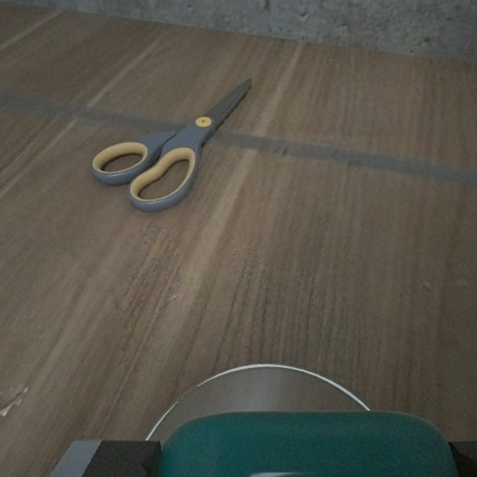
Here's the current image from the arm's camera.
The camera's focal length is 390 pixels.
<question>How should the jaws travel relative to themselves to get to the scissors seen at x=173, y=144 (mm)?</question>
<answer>66 millimetres to the left, 93 millimetres up, 258 millimetres forward</answer>
